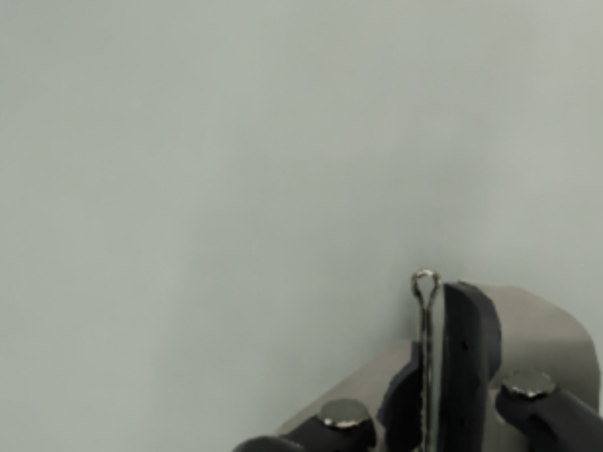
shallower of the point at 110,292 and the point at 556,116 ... the point at 556,116
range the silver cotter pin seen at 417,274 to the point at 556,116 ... 5.8 centimeters
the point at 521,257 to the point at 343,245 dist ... 4.7 centimeters
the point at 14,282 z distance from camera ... 16.6 centimeters
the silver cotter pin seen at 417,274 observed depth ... 12.8 centimeters
